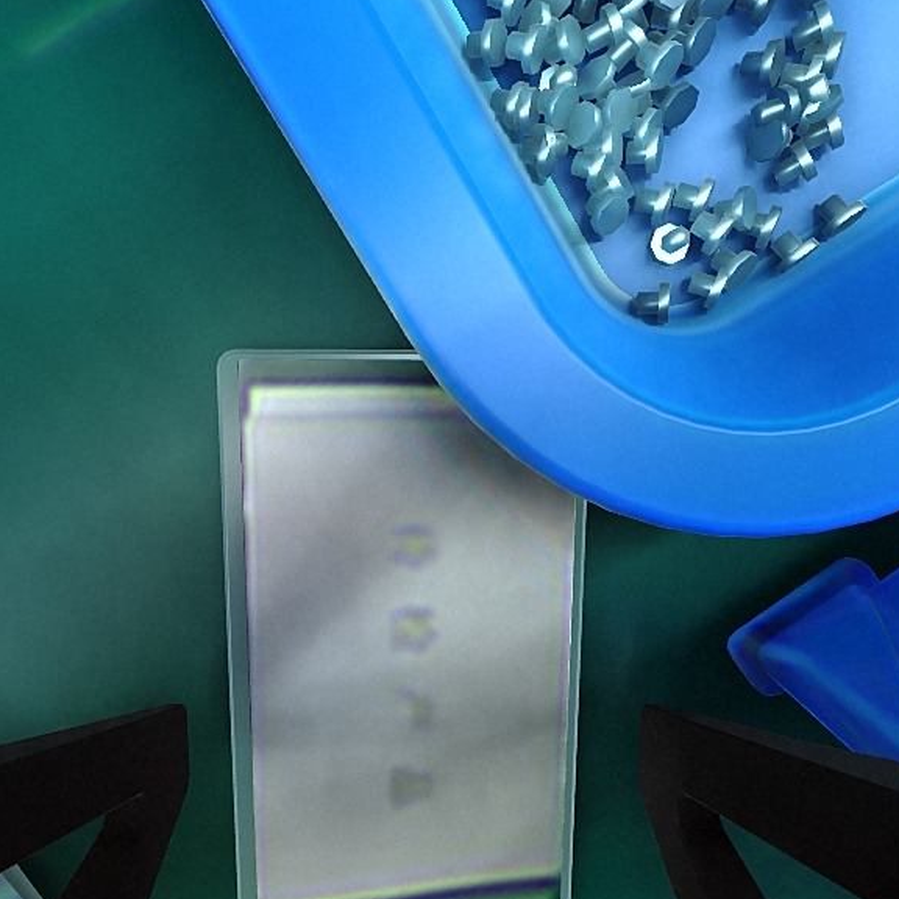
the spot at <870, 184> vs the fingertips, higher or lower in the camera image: higher
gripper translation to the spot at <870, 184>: 70 millimeters to the right, 88 millimeters up and 6 millimeters forward
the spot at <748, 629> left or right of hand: right
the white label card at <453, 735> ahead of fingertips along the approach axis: 5 millimeters
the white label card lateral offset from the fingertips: 7 millimeters to the right
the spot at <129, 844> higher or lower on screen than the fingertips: lower
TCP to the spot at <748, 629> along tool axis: 6 millimeters
